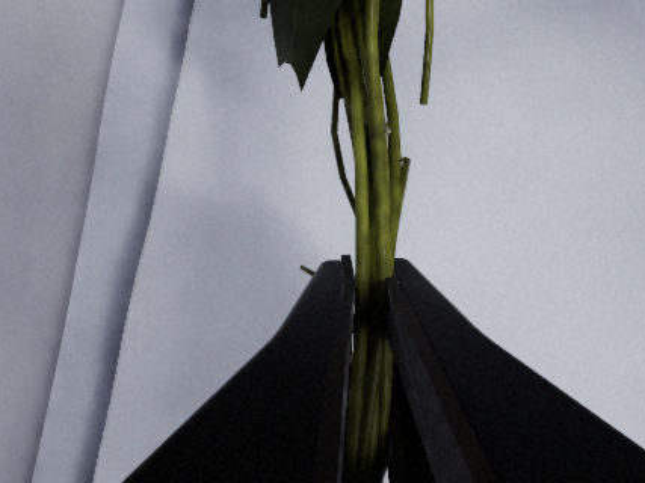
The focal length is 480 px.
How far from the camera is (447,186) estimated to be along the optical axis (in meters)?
0.177

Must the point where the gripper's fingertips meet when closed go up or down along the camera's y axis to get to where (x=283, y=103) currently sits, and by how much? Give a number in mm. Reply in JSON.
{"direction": "up", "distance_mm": 62}

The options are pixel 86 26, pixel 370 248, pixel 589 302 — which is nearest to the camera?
pixel 370 248

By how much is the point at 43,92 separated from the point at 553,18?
0.668 feet

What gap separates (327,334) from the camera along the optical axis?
0.060 metres

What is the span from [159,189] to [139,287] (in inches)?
1.45

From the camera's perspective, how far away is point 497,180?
0.579 ft

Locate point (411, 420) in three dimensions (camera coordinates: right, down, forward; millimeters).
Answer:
(15, 30, 79)

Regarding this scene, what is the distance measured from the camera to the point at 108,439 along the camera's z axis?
171 millimetres

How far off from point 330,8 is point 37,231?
0.525 ft

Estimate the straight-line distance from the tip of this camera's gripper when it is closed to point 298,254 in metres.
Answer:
0.083

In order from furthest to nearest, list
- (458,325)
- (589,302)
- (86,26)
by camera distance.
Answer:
1. (86,26)
2. (589,302)
3. (458,325)

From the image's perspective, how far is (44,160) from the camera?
0.627ft

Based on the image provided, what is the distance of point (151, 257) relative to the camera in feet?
0.579

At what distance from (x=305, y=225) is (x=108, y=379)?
3.67 inches

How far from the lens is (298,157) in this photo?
181mm

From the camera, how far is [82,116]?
0.192m

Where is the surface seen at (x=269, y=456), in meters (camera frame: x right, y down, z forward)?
(-0.004, 0.018, 0.039)

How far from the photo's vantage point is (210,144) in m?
0.185

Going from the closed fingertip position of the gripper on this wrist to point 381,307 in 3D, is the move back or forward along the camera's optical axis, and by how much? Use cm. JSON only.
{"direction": "back", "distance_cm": 1.7}

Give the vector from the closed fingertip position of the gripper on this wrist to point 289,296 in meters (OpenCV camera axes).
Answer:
(-0.021, 0.011, 0.080)

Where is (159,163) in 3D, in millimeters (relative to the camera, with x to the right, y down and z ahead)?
(-63, -30, 187)

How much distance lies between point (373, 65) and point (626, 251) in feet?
0.470

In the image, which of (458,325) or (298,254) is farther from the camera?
(298,254)

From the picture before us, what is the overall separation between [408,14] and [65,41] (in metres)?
0.138

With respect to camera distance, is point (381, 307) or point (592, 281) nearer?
point (381, 307)
